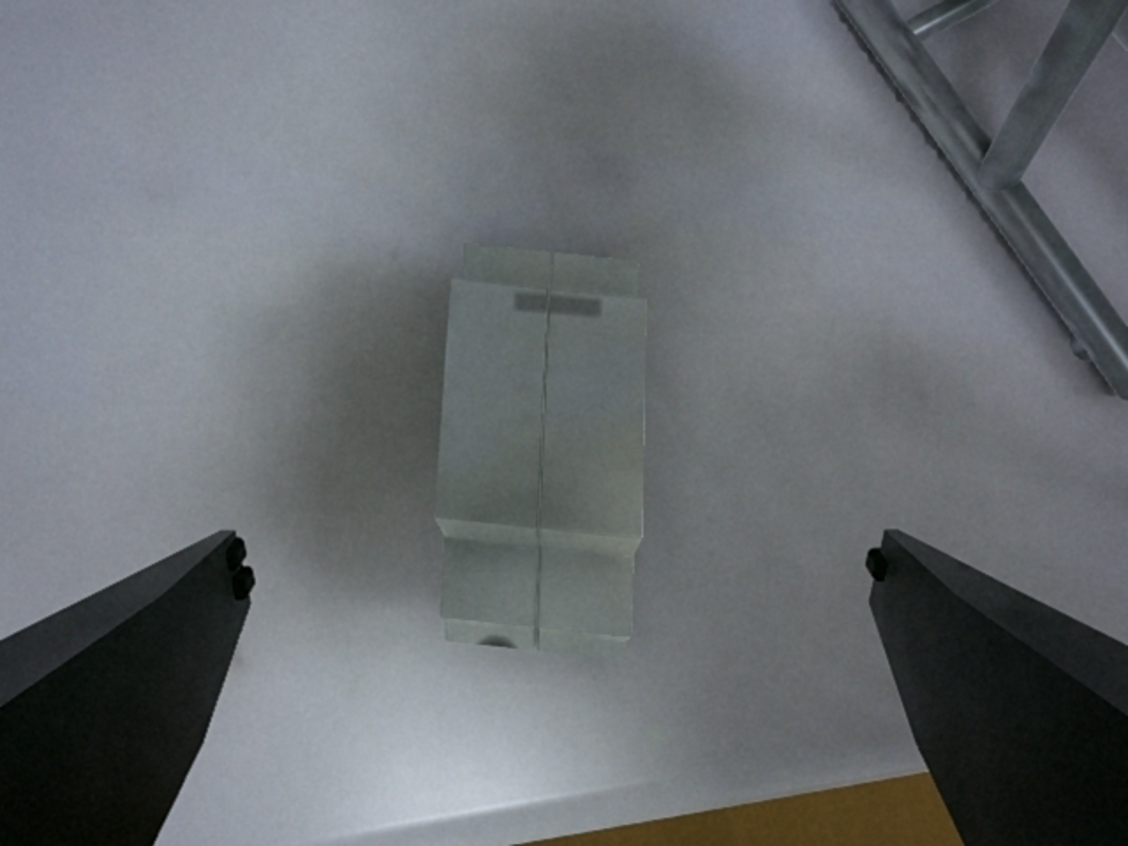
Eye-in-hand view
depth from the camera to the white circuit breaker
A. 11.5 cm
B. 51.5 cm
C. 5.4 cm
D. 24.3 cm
A
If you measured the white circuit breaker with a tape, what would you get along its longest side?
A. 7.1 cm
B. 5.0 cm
A
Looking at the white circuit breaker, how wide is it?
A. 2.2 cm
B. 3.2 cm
B
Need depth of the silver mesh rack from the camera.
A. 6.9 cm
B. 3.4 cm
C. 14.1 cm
C
